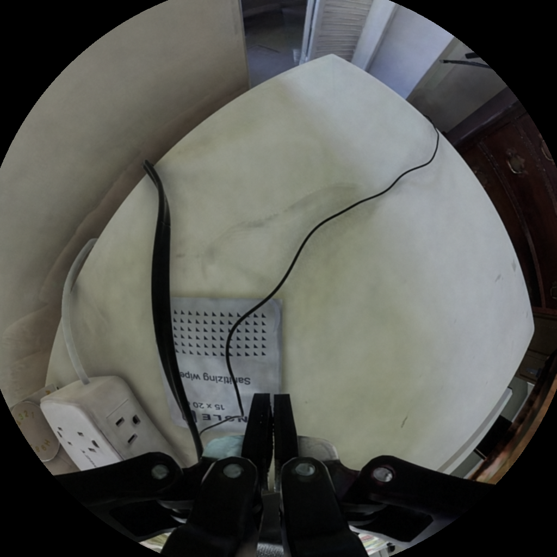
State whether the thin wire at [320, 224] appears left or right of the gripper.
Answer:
right
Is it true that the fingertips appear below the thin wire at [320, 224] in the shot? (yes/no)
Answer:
yes
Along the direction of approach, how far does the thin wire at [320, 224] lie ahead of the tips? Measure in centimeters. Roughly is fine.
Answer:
about 1 centimeter
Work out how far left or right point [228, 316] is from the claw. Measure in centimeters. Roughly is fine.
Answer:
2 centimeters to the left
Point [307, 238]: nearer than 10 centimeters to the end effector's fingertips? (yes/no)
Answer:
yes
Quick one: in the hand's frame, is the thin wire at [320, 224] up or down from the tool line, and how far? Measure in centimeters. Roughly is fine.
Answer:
8 centimeters up
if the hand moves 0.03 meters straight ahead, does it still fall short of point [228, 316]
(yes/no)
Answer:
no
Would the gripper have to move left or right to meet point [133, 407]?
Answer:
left
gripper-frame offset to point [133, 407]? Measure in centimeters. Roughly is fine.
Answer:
9 centimeters to the left, 2 centimeters down, 1 centimeter forward
